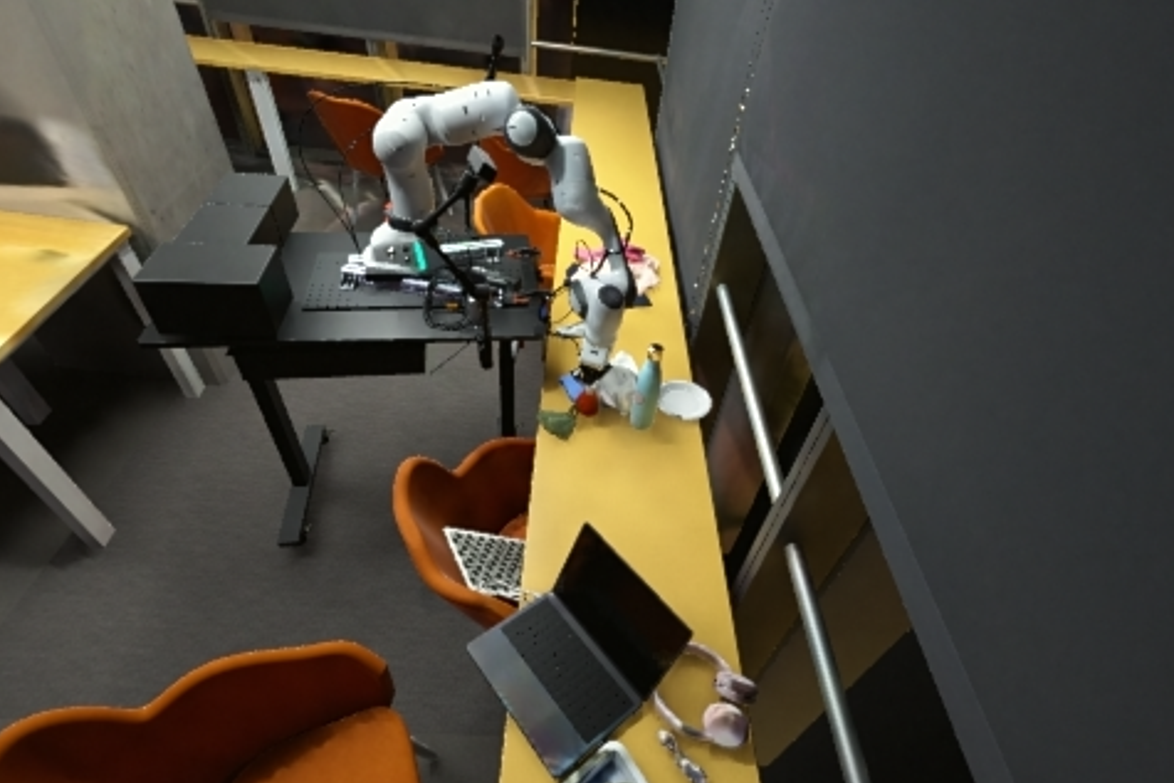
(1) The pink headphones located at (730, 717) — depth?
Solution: Around 103.7cm.
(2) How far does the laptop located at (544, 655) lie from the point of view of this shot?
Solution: Around 113.2cm.
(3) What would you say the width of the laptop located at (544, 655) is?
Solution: Around 34.6cm.
